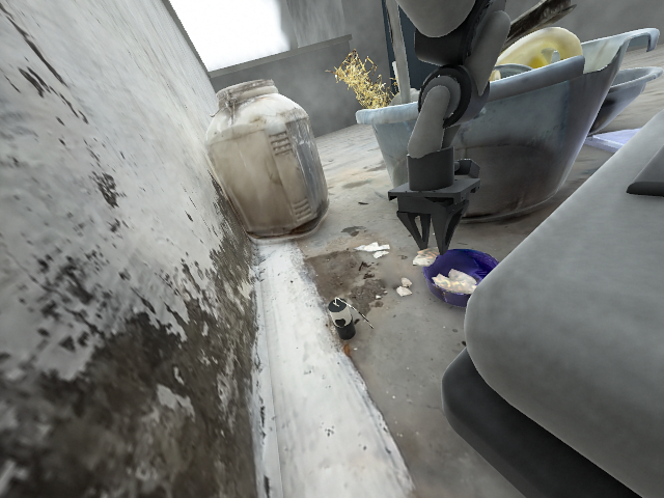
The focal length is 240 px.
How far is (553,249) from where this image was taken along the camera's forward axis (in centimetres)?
12.9

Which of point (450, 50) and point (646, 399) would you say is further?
point (450, 50)

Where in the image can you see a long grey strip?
(393, 5)

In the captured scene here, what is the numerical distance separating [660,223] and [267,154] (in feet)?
1.86

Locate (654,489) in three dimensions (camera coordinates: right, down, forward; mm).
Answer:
(115, 86, 84)

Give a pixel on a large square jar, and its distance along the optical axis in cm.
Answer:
[254, 174], 57.7 cm

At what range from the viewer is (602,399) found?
88mm

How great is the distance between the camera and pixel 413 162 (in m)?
0.30

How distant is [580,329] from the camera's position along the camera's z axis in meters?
0.10

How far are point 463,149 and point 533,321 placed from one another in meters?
0.40

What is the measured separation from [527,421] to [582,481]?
0.088ft

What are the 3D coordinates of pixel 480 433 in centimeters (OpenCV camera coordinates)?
(9.5, 11.7, 15.1)

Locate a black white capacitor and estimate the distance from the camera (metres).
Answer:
[335,310], 0.321 metres

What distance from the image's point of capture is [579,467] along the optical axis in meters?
0.12

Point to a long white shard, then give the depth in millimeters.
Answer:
(421,258), 322 millimeters

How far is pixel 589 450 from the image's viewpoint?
9.9 cm

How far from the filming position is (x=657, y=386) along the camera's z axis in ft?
0.26

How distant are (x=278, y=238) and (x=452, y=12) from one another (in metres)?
0.57

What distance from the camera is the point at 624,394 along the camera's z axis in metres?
0.08

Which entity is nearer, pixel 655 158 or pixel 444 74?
pixel 655 158

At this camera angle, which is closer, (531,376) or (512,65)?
(531,376)
